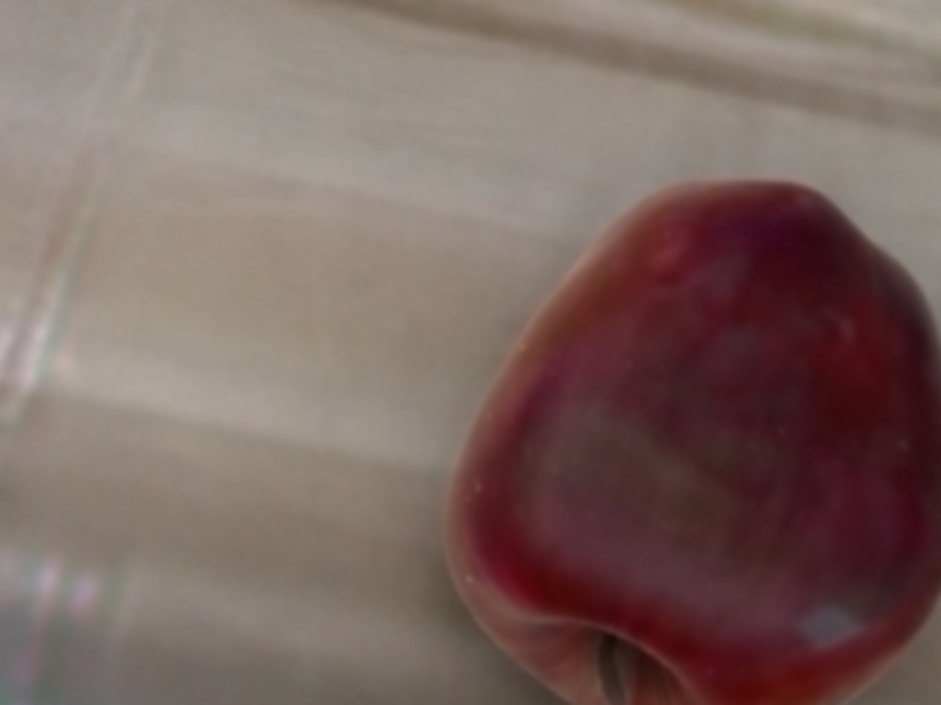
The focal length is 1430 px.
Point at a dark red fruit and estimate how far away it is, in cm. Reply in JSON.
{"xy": [658, 494], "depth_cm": 16.2}
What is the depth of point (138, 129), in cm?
23.9
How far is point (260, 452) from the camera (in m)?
0.216
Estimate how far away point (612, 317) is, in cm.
17.4
